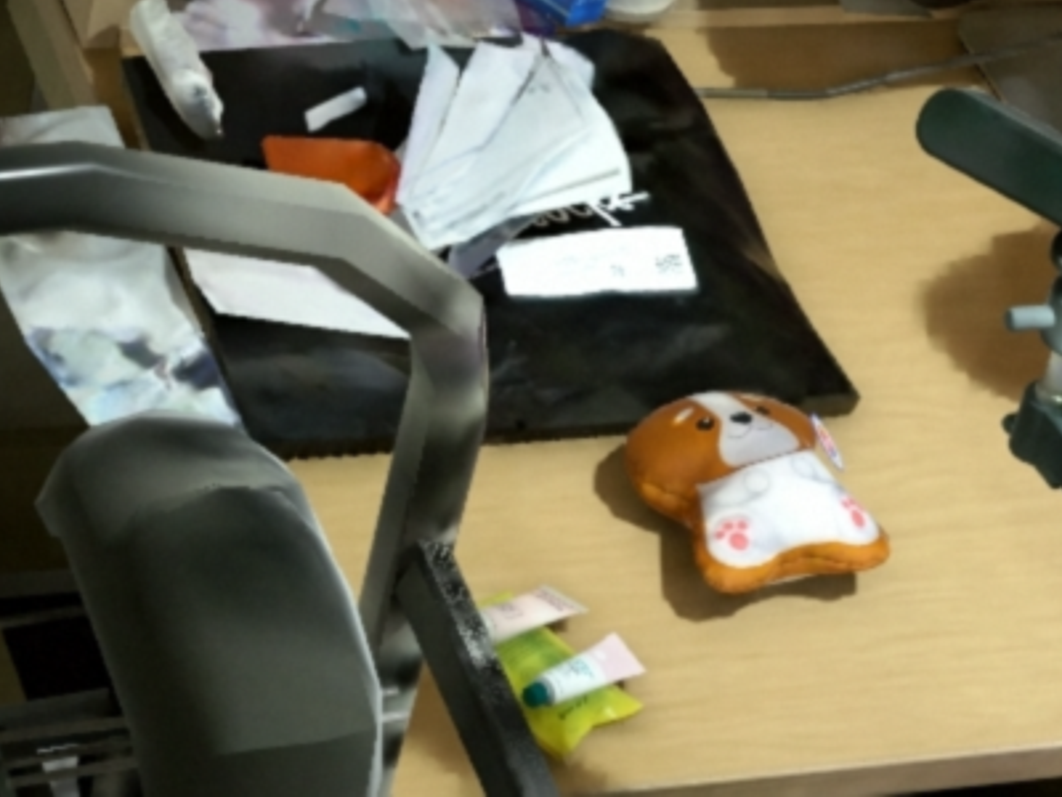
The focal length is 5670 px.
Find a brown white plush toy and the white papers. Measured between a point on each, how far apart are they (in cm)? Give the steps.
Brown white plush toy: pixel (765, 532), depth ≈ 277.1 cm
White papers: pixel (463, 142), depth ≈ 289.8 cm
Gap in the image plane ≈ 24.7 cm
Depth gap = 289.8 − 277.1 = 12.7 cm
Total distance = √(gap in the image plane² + depth gap²) = √(24.7² + 12.7²) = 27.8 cm
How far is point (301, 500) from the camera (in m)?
1.564
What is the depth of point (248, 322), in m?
2.847
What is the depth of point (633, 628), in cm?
277.1
